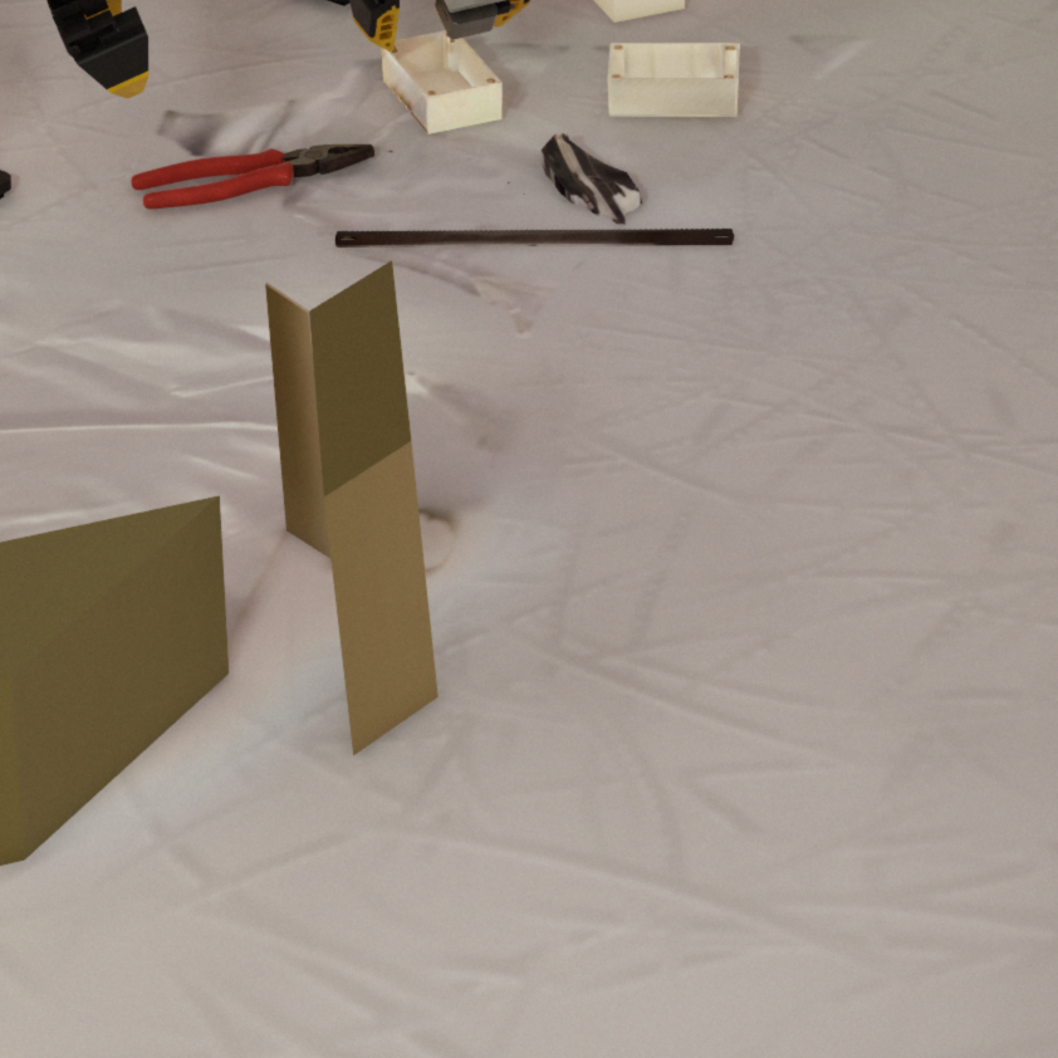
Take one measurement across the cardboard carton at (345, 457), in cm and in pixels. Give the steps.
True span ≈ 33.5 cm
Edge pixels: (329, 297), (375, 741)
Span in pixels = sqrt((375 - 329)^2 + (741 - 297)^2) = 446 px
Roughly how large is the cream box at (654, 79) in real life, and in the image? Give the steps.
True span ≈ 11.0 cm
Edge pixels: (607, 79), (738, 79)
Span in pixels = 738 - 607 = 131 px
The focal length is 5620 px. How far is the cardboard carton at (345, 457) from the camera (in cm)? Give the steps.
Depth = focal length * true span / span in pixels = 5620 * 33.5 / 446 = 422.1 cm
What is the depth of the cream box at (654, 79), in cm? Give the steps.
Depth = focal length * true span / span in pixels = 5620 * 11.0 / 131 = 471.9 cm
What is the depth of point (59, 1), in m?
4.401
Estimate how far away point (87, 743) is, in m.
3.886
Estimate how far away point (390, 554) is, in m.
3.915
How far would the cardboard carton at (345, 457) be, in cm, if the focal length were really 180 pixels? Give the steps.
Depth = focal length * true span / span in pixels = 180 * 33.5 / 446 = 13.5 cm
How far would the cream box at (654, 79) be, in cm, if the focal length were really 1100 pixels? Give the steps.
Depth = focal length * true span / span in pixels = 1100 * 11.0 / 131 = 92.4 cm
